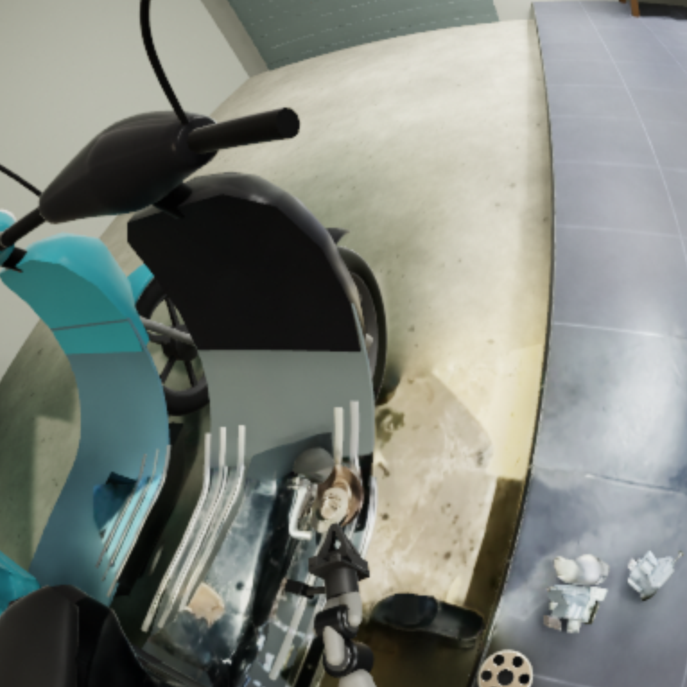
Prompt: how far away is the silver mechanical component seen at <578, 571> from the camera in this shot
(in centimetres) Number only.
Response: 71.2

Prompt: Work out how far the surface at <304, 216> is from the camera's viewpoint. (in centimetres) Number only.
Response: 70.5

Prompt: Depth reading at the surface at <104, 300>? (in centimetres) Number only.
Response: 102.5

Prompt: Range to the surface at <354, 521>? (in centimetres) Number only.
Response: 86.7

